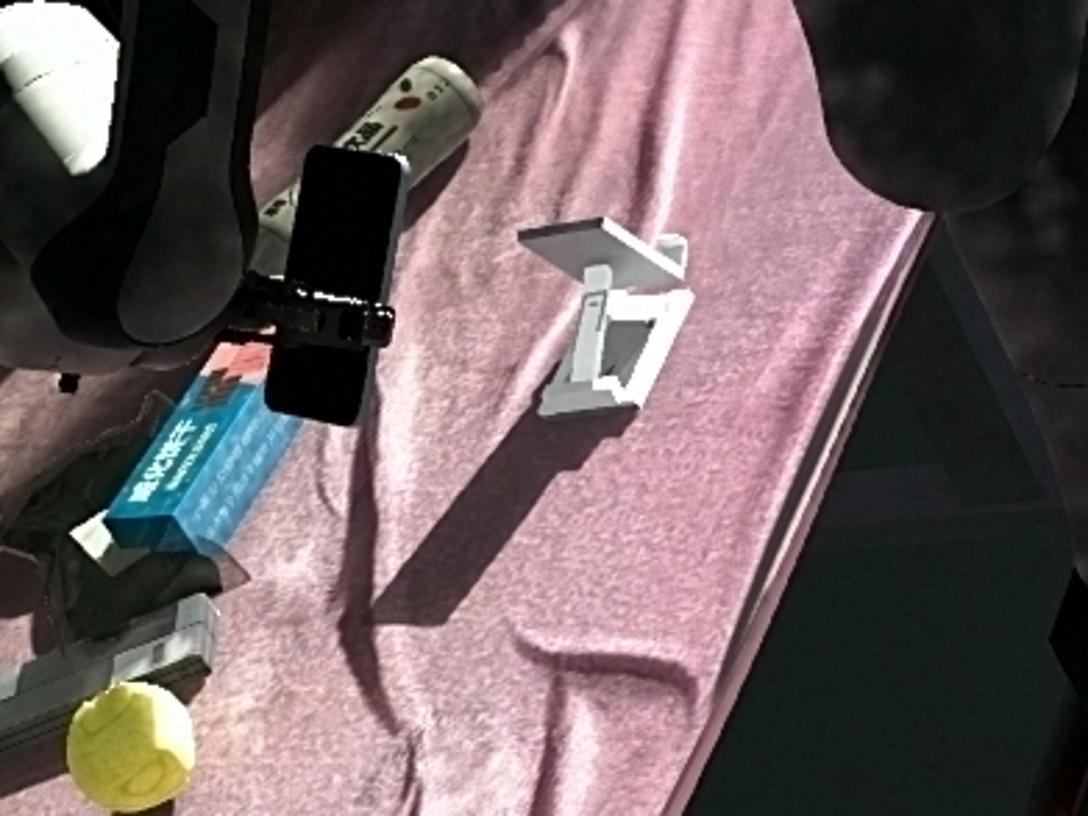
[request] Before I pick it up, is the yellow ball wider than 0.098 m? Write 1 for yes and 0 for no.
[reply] 0
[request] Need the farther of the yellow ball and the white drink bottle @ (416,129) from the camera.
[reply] The white drink bottle.
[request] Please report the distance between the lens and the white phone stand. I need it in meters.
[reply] About 1.94 m.
